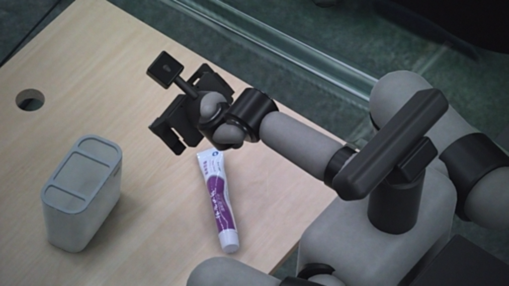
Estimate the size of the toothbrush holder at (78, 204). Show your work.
True span ~ 18.4 cm
Edge pixels: (48, 240), (116, 143)
Apparent span = sqrt((116 - 48)**2 + (240 - 143)**2) = 118 px
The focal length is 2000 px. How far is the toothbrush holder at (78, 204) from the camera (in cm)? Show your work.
Distance from the camera = focal length * true span / apparent span = 2000 * 18.4 / 118 = 311.9 cm
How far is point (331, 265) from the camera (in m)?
2.322
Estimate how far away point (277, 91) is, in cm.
411.7
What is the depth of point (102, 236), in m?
3.151
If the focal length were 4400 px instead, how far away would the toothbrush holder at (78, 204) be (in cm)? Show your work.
Distance from the camera = focal length * true span / apparent span = 4400 * 18.4 / 118 = 686.1 cm
